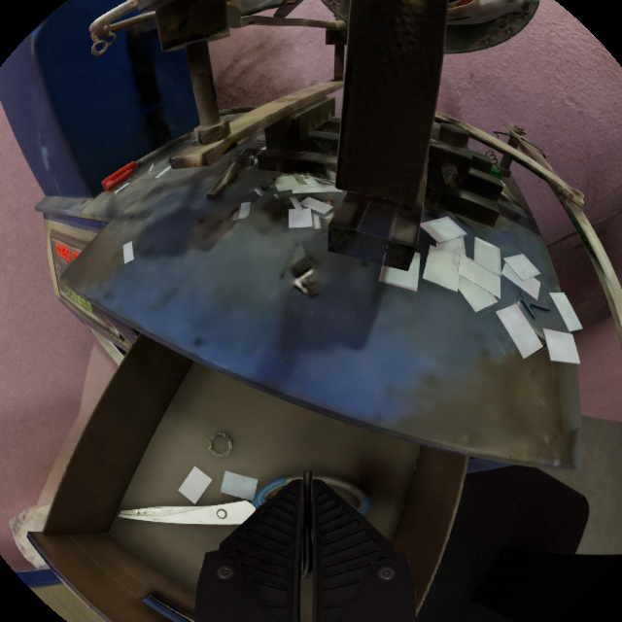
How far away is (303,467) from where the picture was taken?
186mm

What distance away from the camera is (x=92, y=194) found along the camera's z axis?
18.2 cm

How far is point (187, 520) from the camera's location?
0.149 m

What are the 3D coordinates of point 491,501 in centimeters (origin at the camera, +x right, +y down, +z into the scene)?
(39.7, 41.9, 40.3)

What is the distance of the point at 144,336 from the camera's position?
165 mm

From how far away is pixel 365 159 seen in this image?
0.063 metres

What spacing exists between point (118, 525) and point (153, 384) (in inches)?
5.57

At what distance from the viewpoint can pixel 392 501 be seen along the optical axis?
0.168 meters

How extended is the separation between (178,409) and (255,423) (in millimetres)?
71

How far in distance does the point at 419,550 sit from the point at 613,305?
17.9 cm

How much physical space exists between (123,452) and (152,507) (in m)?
0.051

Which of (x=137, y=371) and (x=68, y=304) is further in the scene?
(x=68, y=304)

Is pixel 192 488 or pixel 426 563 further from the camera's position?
pixel 192 488

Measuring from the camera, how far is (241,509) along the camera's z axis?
0.159 metres

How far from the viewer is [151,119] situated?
204mm

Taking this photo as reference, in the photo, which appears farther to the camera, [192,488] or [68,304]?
[68,304]

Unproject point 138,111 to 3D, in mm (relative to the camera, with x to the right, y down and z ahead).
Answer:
(-175, -202, 184)
